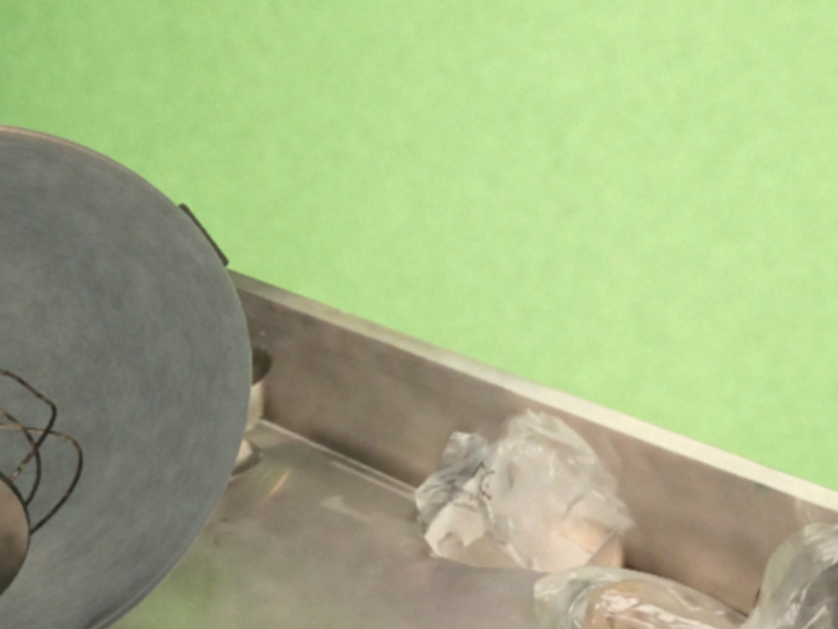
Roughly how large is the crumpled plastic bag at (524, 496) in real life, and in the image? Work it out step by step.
Real size ~ 16.7 cm
Endpoints: (421, 523), (596, 479)
Apparent size = sqrt((596 - 421)**2 + (523 - 479)**2) = 180 px
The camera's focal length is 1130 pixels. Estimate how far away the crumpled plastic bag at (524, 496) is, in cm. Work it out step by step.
Depth = focal length * real size / apparent size = 1130 * 16.7 / 180 = 104.8 cm
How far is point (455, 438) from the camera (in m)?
1.115
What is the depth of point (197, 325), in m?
0.866
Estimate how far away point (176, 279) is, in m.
0.861
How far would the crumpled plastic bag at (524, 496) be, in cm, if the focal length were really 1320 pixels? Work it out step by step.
Depth = focal length * real size / apparent size = 1320 * 16.7 / 180 = 122.5 cm
